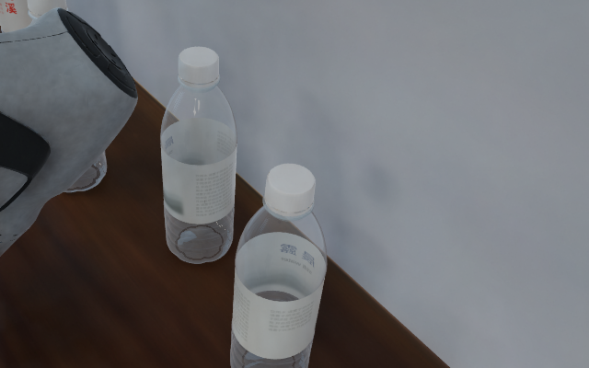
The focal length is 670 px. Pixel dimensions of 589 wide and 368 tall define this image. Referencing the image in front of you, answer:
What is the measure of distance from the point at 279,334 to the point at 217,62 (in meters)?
0.207

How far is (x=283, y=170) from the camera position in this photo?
416 millimetres

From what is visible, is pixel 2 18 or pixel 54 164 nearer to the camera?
pixel 54 164

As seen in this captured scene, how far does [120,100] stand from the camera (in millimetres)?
394

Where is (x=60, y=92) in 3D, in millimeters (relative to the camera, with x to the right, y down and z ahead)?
(-129, -50, 367)

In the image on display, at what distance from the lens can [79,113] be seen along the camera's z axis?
1.251ft

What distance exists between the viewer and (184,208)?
570 mm

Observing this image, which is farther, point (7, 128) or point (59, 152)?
point (59, 152)

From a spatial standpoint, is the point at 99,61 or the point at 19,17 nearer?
the point at 99,61

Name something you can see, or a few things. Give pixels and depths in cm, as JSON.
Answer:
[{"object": "water bottle", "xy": [290, 257], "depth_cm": 42.4}]

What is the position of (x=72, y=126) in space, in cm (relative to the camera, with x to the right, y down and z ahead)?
(-12.8, -3.3, 38.4)

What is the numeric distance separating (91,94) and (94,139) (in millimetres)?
35

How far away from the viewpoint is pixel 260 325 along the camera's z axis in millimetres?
463

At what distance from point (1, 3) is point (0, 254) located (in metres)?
0.418

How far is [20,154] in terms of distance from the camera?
13.88 inches

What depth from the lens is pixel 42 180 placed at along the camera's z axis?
1.323 feet

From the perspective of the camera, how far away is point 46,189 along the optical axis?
412mm

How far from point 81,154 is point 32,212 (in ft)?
0.201
